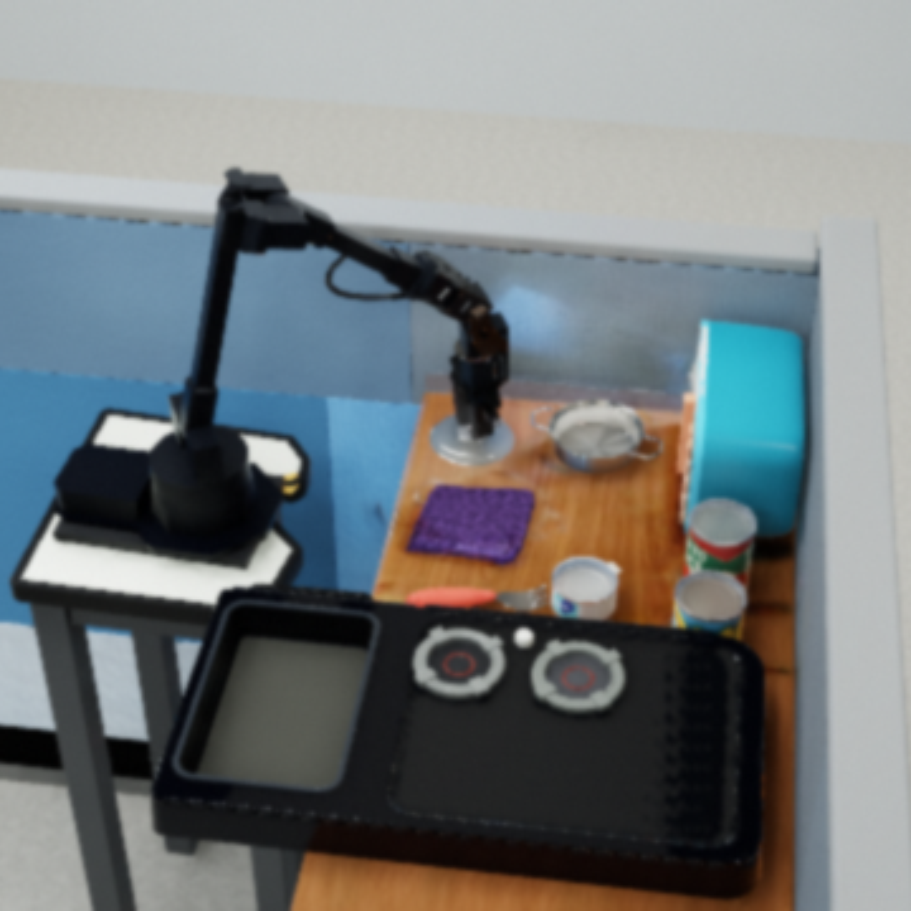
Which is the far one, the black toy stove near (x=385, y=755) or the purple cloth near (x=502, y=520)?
purple cloth
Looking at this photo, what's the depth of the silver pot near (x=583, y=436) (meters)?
2.04
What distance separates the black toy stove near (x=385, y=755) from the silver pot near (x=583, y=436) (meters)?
0.54
